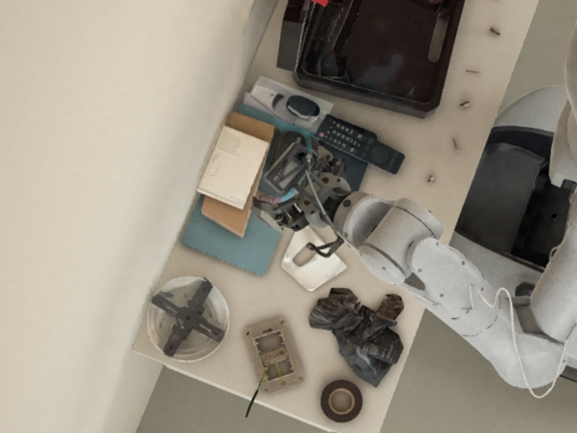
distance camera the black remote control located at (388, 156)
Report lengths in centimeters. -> 210 cm
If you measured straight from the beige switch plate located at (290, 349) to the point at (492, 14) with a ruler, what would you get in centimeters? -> 72 cm
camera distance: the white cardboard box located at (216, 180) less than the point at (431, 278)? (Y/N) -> N
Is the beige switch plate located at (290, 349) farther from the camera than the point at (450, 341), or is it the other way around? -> the point at (450, 341)
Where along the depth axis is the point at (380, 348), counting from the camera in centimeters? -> 204 cm
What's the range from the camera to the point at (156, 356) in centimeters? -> 204 cm
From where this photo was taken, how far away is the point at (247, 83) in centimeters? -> 214 cm
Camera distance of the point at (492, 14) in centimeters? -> 219 cm
